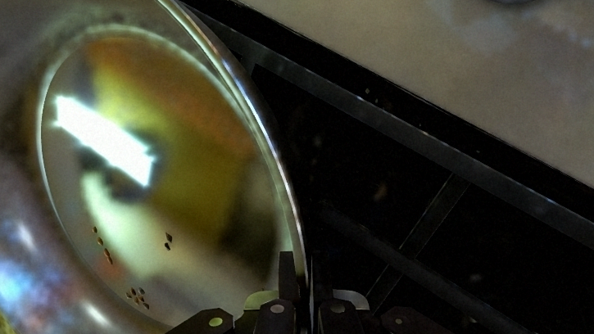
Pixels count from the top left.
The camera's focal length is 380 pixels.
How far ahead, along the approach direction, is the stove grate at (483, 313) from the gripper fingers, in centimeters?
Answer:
1.7cm.
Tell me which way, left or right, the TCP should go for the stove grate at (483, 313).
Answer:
I'm going with right.
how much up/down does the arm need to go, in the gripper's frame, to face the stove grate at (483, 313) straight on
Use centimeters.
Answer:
3.5cm down in the wrist view.
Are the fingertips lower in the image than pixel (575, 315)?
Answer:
No.
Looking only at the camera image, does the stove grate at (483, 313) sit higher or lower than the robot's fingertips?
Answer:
In the camera image, the stove grate at (483, 313) appears lower than the robot's fingertips.
